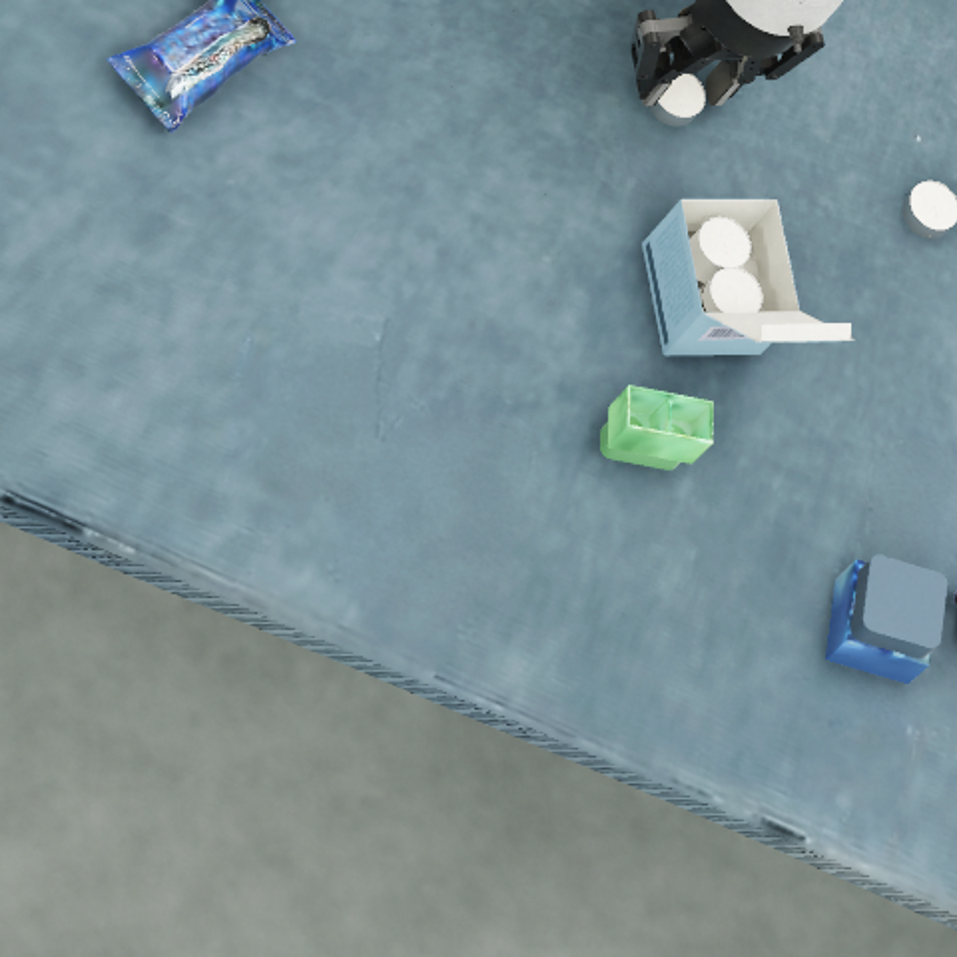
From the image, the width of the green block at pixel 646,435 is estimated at 7 centimeters.
